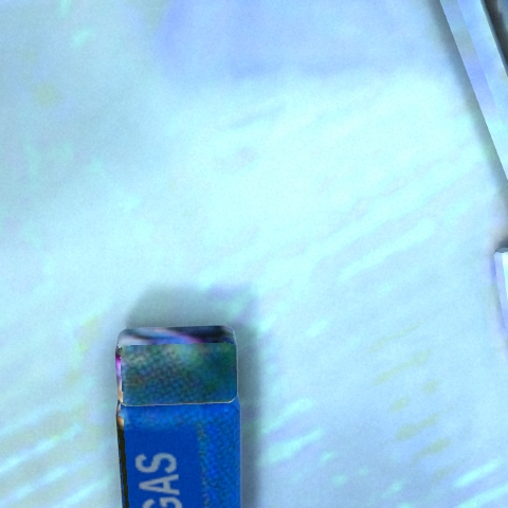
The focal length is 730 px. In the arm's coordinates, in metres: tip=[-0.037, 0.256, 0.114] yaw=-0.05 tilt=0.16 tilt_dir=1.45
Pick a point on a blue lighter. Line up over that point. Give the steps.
Blue lighter: at (188, 378)
Where the gripper would land: (187, 378)
Offset right in the image ≈ 0.000 m
Offset up in the image ≈ 0.000 m
Image right, in the arm's axes = (cos(yaw), sin(yaw)) = (cos(-0.05), sin(-0.05)) = (0.999, -0.050)
Image up, in the arm's axes = (-sin(yaw), cos(yaw)) = (0.050, 0.999)
Move = offset right × image right + offset up × image up = 0.000 × (0.999, -0.050) + 0.000 × (0.050, 0.999) = (0.000, 0.000) m
Goal = tip + move = (-0.037, 0.256) + (0.000, 0.000) = (-0.037, 0.256) m
Distance to move = √(0.000² + 0.000²) = 0.000 m
Lined up before moving (within 0.02 m)? 0.000 < 0.02, so yes
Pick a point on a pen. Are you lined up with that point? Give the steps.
Pen: at (463, 16)
Where the gripper would land: (187, 378)
Offset right in the image ≈ 0.042 m
Offset up in the image ≈ 0.056 m
Image right, in the arm's axes = (cos(yaw), sin(yaw)) = (cos(-0.05), sin(-0.05)) = (0.999, -0.050)
Image up, in the arm's axes = (-sin(yaw), cos(yaw)) = (0.050, 0.999)
Move = offset right × image right + offset up × image up = 0.042 × (0.999, -0.050) + 0.056 × (0.050, 0.999) = (0.045, 0.054) m
Goal = tip + move = (-0.037, 0.256) + (0.045, 0.054) = (0.008, 0.310) m
Distance to move = √(0.045² + 0.054²) = 0.070 m
Lined up (within 0.02 m)? 0.070 ≥ 0.02, so no
